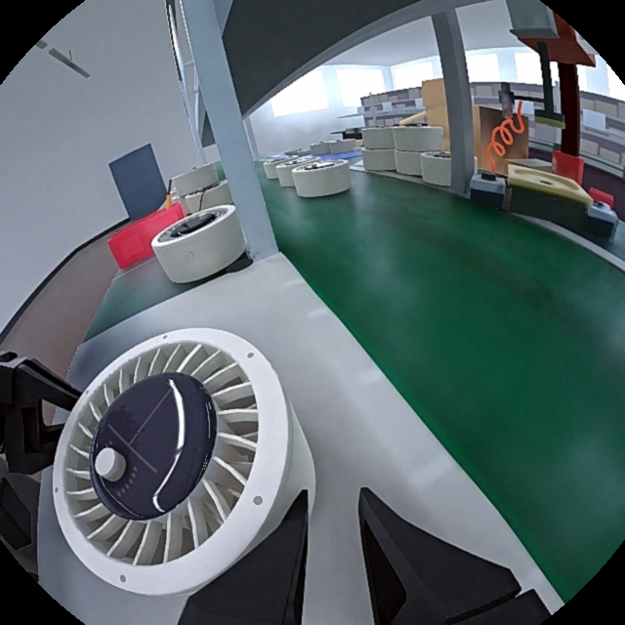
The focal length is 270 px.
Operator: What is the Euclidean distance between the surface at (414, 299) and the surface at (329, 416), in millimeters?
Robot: 142
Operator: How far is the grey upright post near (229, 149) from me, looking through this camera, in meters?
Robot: 0.261
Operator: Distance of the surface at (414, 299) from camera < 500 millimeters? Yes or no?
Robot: Yes
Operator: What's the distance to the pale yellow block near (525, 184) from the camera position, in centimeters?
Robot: 31.6
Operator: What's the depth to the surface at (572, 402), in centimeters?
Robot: 11.8
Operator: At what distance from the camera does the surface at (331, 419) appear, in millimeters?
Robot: 159
